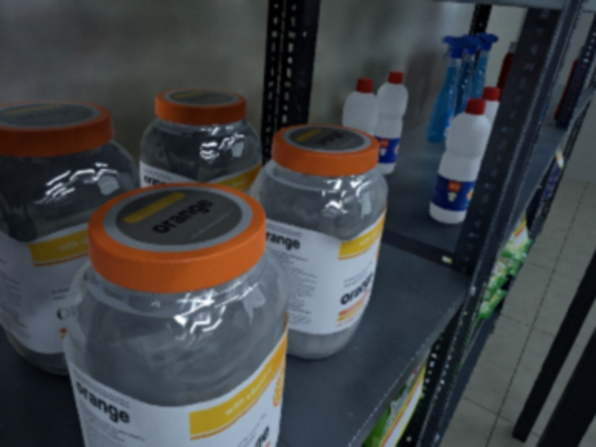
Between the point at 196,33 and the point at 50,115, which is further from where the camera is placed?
the point at 196,33

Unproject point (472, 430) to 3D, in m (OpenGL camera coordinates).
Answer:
(0.571, -0.680, -1.497)

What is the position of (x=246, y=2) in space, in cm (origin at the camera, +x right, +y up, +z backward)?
(-13.2, 55.8, -112.3)

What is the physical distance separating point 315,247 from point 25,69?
2.148 feet

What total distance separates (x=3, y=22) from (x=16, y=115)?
46.7 cm

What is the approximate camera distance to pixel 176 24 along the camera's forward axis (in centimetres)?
97.0

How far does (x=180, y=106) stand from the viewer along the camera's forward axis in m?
0.49

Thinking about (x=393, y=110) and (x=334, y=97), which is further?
(x=334, y=97)

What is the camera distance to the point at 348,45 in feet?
5.27

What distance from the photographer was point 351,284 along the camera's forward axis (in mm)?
442

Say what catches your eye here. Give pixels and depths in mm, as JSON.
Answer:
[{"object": "orange lid jar", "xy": [169, 365], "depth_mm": 227}, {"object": "blue spray bottle", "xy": [444, 118], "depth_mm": 1235}]

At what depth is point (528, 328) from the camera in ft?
6.58

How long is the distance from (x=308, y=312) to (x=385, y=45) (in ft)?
5.45

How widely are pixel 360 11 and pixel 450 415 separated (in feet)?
4.51

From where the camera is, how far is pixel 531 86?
1.785 feet

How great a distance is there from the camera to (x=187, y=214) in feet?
0.86

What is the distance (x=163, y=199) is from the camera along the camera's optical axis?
0.28 meters

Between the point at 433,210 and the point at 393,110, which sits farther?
the point at 393,110
